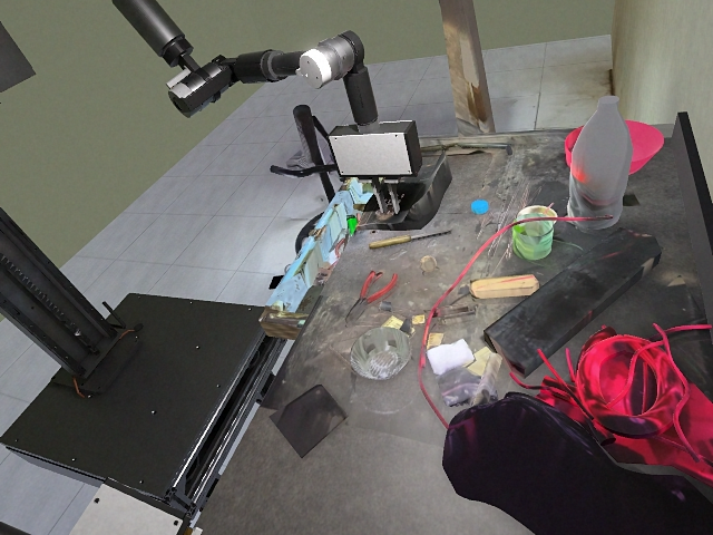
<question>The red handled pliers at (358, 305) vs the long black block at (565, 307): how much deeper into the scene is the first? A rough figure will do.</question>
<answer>0.12 metres.</answer>
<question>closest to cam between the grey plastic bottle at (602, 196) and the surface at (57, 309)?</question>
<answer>The grey plastic bottle at (602, 196).</answer>
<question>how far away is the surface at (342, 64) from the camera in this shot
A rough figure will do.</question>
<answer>0.65 metres.</answer>
